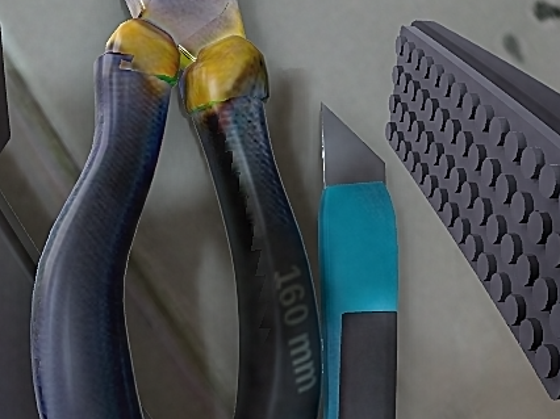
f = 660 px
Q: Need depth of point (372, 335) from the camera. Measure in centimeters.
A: Point (372, 335) lies at roughly 16.0 cm from the camera.
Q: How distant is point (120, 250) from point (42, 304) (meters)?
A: The distance from point (42, 304) to point (120, 250) is 0.020 m.
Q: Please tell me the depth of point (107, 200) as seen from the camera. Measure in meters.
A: Looking through the camera, point (107, 200) is about 0.137 m away.
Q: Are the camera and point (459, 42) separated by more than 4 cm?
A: Yes
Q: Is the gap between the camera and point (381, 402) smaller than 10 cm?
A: No
